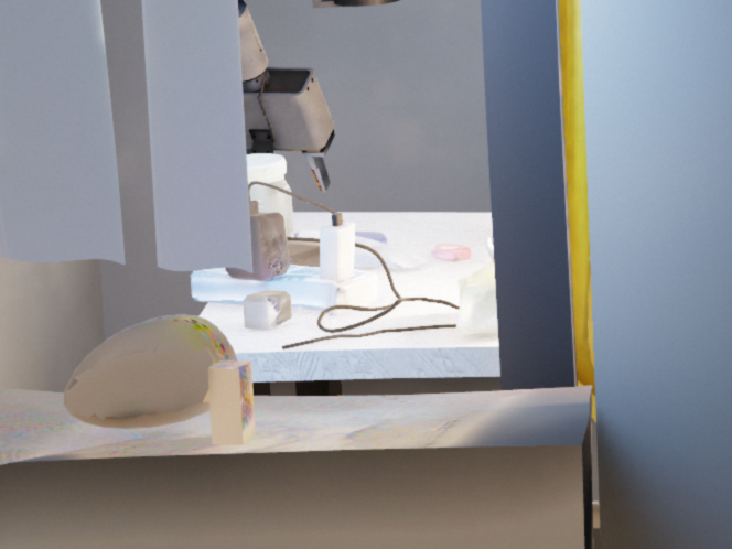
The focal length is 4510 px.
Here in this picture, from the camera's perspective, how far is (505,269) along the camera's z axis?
4.27 metres

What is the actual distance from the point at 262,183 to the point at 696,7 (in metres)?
0.66

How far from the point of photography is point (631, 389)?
4.20 meters

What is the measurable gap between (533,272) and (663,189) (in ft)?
0.57

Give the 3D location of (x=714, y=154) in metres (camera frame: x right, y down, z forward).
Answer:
(0.320, -0.110, 4.147)

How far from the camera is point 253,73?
498.7 centimetres

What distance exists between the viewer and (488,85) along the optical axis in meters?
4.24

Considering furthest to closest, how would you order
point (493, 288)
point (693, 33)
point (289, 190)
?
1. point (289, 190)
2. point (493, 288)
3. point (693, 33)

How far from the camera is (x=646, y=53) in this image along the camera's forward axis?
13.564 ft

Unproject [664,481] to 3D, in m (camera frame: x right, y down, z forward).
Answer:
(0.278, 0.193, 4.215)

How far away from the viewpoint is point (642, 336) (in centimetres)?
418.9

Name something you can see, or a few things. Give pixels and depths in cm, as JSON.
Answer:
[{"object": "white charger plug", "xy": [331, 264], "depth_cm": 461.4}]

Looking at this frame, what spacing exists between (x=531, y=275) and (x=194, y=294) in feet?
1.78

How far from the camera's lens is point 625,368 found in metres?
4.20

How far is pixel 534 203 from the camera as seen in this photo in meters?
4.25

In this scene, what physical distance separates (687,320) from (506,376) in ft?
0.66

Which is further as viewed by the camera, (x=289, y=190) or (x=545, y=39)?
(x=289, y=190)

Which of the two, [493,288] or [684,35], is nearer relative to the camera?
[684,35]
